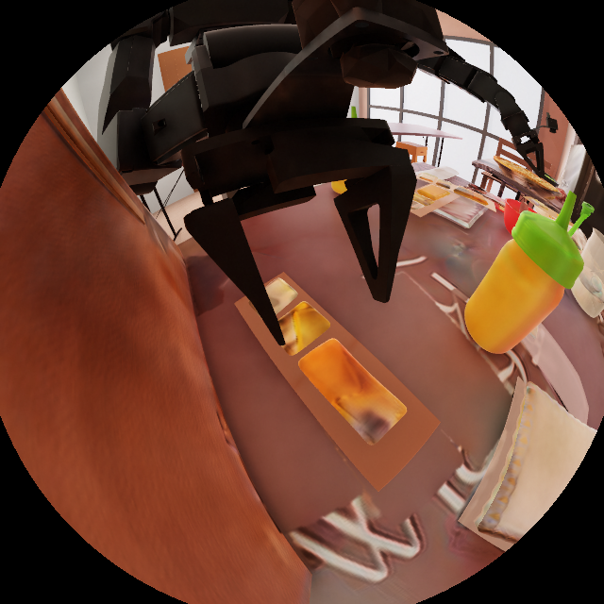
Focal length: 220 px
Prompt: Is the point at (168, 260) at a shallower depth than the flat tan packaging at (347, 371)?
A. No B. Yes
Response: A. No

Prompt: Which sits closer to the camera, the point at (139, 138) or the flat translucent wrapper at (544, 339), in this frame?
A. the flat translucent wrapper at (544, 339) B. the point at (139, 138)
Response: A. the flat translucent wrapper at (544, 339)

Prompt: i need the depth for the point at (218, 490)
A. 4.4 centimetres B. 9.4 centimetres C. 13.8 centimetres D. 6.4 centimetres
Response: D. 6.4 centimetres

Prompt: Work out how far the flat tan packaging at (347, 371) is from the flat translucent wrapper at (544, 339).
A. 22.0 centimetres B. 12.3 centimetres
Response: A. 22.0 centimetres

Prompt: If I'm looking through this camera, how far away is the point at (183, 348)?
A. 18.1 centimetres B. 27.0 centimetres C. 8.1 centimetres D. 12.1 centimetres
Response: D. 12.1 centimetres

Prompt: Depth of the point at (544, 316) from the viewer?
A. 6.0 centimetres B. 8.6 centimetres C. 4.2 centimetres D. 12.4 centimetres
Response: B. 8.6 centimetres

